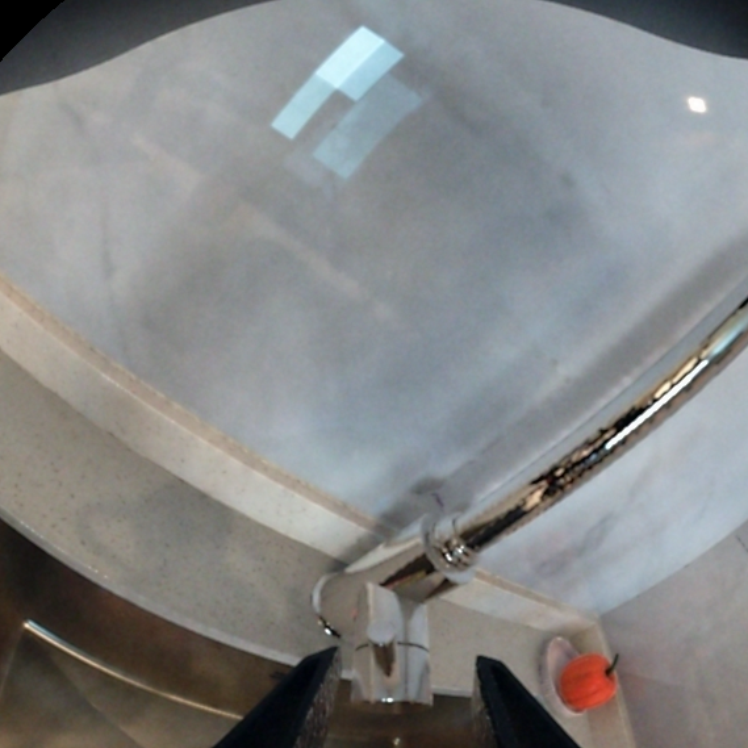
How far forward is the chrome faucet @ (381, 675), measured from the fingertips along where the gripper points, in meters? Still 0.038 m.
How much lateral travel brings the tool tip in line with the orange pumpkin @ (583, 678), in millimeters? My estimate is 184 mm to the right.
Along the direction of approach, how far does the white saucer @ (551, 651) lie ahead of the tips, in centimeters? That'd be 27.6 cm.
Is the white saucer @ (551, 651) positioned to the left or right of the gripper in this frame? Right, that's it.
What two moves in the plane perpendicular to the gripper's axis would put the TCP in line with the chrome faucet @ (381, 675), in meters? Shift 0.009 m to the left and 0.029 m down.
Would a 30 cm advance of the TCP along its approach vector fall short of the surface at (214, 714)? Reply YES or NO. NO
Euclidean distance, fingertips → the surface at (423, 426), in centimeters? Looks like 13.9 cm.
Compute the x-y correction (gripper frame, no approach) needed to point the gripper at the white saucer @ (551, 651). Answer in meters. The alignment correction needed for the white saucer @ (551, 651) in the tool frame is 0.168 m to the right and 0.194 m down.
